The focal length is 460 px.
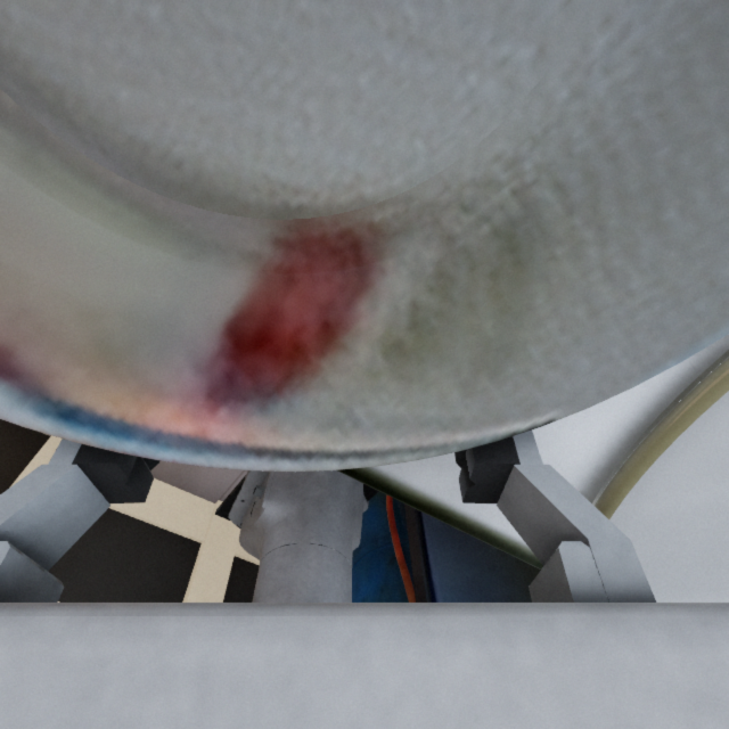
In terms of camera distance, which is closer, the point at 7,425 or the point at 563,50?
the point at 563,50

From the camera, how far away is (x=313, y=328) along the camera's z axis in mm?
90

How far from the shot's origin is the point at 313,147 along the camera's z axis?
0.08 metres

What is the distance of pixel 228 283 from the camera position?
8.9cm

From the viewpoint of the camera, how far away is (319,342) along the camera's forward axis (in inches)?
3.56

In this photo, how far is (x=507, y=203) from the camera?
8.2 centimetres

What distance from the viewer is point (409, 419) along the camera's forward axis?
92mm

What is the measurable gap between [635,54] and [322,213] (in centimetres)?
5.5

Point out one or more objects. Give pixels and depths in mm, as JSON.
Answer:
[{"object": "gas hose", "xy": [395, 541], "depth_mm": 869}]

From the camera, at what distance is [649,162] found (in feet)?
0.24

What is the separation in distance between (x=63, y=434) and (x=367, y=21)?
0.298 feet

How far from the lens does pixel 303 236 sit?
0.285ft

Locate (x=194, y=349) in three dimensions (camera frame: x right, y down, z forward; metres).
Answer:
(-0.033, -0.003, 0.089)

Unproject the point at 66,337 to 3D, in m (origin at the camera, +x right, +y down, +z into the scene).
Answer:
(-0.055, -0.005, 0.085)

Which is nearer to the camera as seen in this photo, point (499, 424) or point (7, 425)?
point (499, 424)

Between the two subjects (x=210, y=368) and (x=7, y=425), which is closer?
(x=210, y=368)

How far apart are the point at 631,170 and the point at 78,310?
9.9 centimetres

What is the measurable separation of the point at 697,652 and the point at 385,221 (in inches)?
3.25
